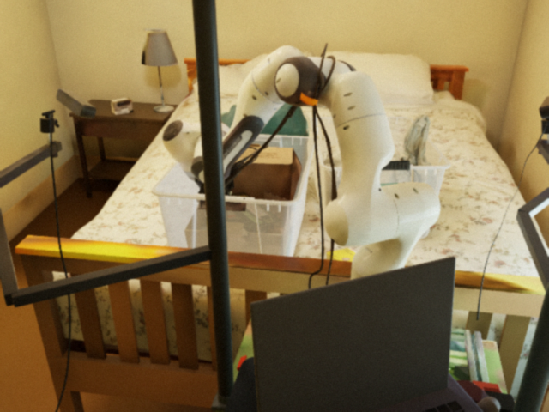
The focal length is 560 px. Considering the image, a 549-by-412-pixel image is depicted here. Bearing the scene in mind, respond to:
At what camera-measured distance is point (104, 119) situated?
3.398 m

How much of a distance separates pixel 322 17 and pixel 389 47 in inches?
16.91

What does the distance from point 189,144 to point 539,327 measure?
95.2 centimetres

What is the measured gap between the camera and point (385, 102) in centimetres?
289.1

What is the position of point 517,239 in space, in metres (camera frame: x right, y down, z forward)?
(0.742, 0.101, 1.698)

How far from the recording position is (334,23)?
328.1cm

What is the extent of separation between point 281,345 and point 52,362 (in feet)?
3.775

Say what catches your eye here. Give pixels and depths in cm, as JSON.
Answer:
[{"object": "small rectangular block", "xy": [119, 106], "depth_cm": 337.1}, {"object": "bedside lamp", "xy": [156, 46], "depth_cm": 323.6}]

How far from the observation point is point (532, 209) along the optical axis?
3.709 feet

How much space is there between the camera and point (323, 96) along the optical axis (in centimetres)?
116.3

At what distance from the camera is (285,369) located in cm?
78.8

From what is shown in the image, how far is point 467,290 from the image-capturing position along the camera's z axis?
1.330 m

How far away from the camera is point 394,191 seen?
1.114 m

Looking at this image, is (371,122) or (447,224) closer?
(371,122)

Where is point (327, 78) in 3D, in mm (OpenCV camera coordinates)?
(109, -262, 1147)

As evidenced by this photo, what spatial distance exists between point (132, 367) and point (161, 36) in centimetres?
218.5

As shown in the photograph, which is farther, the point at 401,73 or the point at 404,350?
the point at 401,73

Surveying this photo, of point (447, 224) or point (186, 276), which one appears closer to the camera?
point (186, 276)
